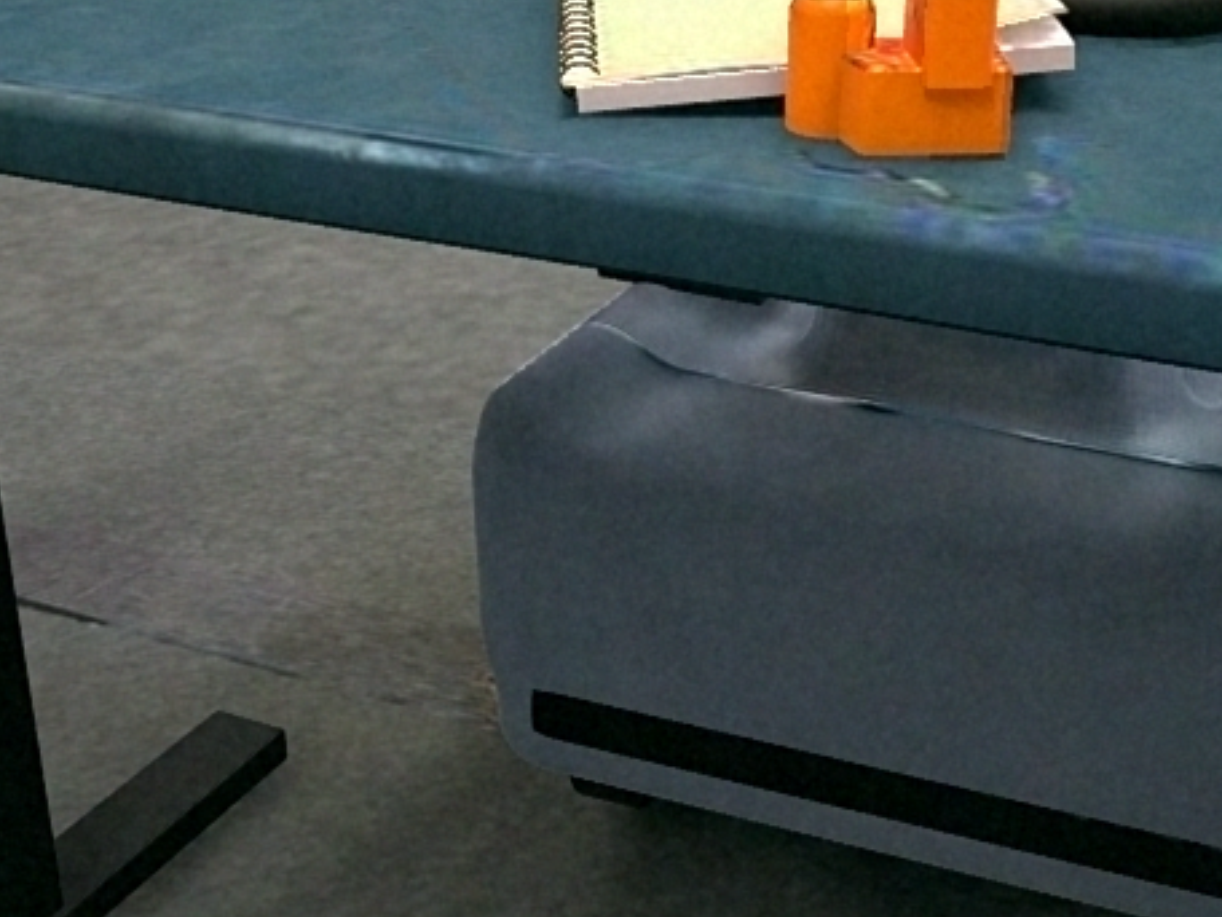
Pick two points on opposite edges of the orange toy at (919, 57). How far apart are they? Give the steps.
Real span ≈ 5.9 cm
Endpoints: (788, 57), (1004, 57)
Apparent span = 1004 - 788 = 216 px
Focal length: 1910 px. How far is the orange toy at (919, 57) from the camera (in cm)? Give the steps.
Depth = focal length × real span / apparent span = 1910 × 5.9 / 216 = 52.2 cm
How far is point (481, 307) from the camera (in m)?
2.473
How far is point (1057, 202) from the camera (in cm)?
48.1
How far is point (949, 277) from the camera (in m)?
0.466
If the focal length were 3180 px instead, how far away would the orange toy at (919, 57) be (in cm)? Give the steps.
Depth = focal length × real span / apparent span = 3180 × 5.9 / 216 = 86.9 cm
